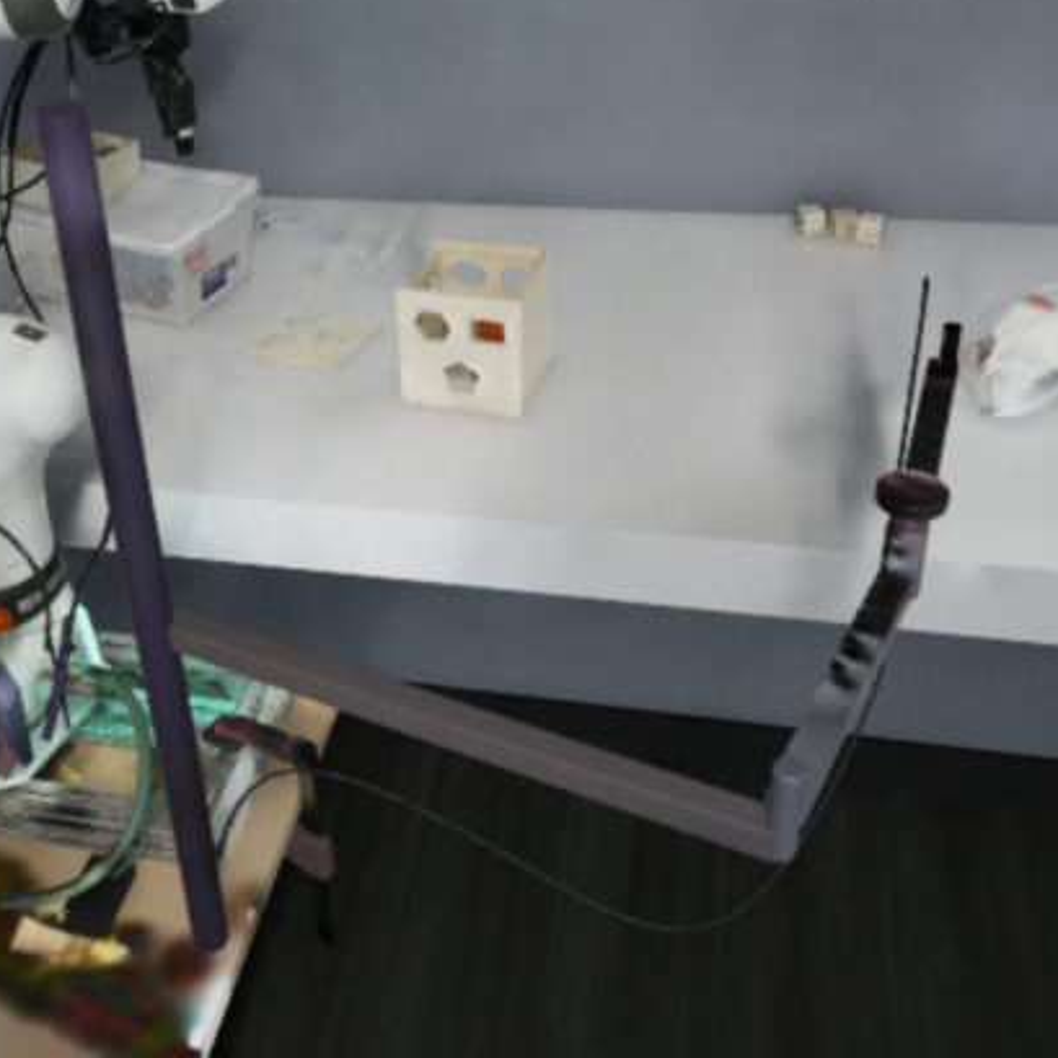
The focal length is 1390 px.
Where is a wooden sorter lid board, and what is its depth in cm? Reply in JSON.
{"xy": [309, 355], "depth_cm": 167.4}
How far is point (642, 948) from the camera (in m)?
2.19
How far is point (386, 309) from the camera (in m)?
1.77
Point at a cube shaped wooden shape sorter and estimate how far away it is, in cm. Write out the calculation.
Location: (428, 345)
Edge pixels: (473, 240), (473, 410)
Apparent span = 410 - 240 = 170 px
True span ~ 20.0 cm
Distance = focal length * true span / apparent span = 1390 * 20.0 / 170 = 163.5 cm
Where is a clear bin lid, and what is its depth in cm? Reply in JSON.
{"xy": [140, 218], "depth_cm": 178.3}
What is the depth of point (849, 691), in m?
0.81
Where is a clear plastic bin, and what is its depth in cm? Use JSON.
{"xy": [174, 283], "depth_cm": 172.5}
